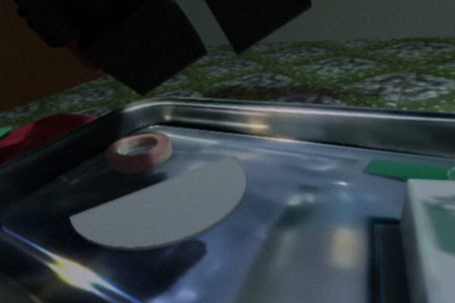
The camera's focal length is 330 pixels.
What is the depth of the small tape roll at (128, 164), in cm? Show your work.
Actual size: about 4.3 cm
Edges: (107, 160), (170, 144)
Size in the image = sqrt((170 - 107)^2 + (160 - 144)^2) = 65 px
Depth = focal length * actual size / size in the image = 330 * 4.3 / 65 = 21.8 cm
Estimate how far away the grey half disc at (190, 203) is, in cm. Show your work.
Actual size: about 8.4 cm
Edges: (90, 242), (246, 183)
Size in the image = sqrt((246 - 90)^2 + (242 - 183)^2) = 167 px
Depth = focal length * actual size / size in the image = 330 * 8.4 / 167 = 16.6 cm
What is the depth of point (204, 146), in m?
0.229
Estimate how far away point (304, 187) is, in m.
0.168
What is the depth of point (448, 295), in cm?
8.1
